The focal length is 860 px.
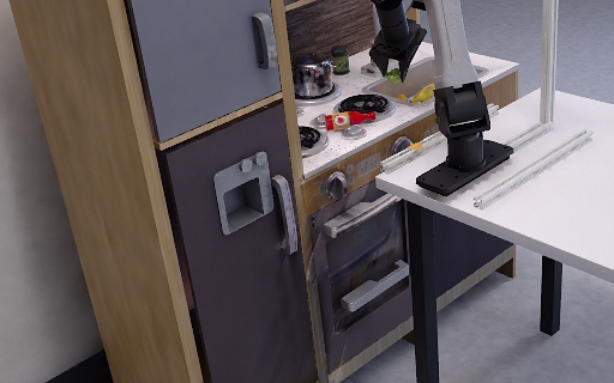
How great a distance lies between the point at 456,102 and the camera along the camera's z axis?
146.2cm

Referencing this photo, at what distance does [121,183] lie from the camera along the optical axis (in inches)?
58.38

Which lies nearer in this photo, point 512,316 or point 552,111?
point 552,111

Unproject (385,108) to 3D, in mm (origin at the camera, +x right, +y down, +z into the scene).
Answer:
(168, -179, 1838)

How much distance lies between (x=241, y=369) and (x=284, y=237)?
0.273 metres

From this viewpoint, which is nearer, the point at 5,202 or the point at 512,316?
the point at 5,202

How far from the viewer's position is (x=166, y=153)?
1.396 meters

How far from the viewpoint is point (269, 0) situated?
144.6 cm

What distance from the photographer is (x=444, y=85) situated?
4.800 feet

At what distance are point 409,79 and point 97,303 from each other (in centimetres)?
88.5

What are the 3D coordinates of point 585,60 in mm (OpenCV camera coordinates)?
(1170, -551, 3598)

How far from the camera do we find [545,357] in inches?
78.75

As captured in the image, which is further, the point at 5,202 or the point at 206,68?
the point at 5,202

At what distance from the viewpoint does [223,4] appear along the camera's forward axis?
1.384 m

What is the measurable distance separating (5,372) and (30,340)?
8.5 centimetres

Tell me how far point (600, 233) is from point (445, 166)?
0.997 ft

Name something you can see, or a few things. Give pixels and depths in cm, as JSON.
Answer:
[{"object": "red sauce bottle", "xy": [338, 123], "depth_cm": 176.3}, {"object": "silver cookware", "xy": [300, 61], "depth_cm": 189.2}, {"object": "fridge door", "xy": [228, 225], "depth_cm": 155.8}, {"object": "silver pot", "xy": [321, 76], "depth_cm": 188.7}, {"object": "green can", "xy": [339, 54], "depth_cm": 203.2}]

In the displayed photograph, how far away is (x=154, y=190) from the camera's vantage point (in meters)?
1.421
